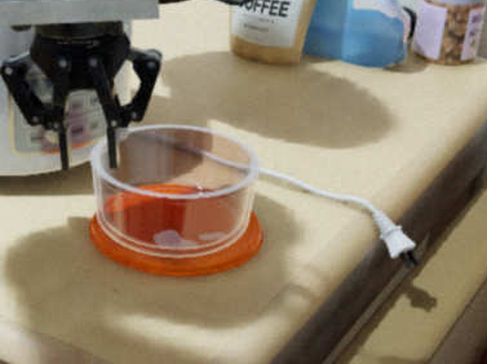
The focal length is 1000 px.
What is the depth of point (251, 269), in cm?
86.3
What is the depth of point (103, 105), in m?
0.842
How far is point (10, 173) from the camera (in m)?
0.959
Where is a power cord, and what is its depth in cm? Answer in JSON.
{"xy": [402, 244], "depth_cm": 93.0}
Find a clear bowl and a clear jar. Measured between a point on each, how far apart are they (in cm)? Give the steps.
Clear bowl: pixel (194, 189), depth ≈ 96.0 cm
Clear jar: pixel (463, 18), depth ≈ 129.5 cm
Gap in the image plane ≈ 43.6 cm
Depth gap = 129.5 − 96.0 = 33.5 cm
Total distance = √(gap in the image plane² + depth gap²) = √(43.6² + 33.5²) = 55.0 cm
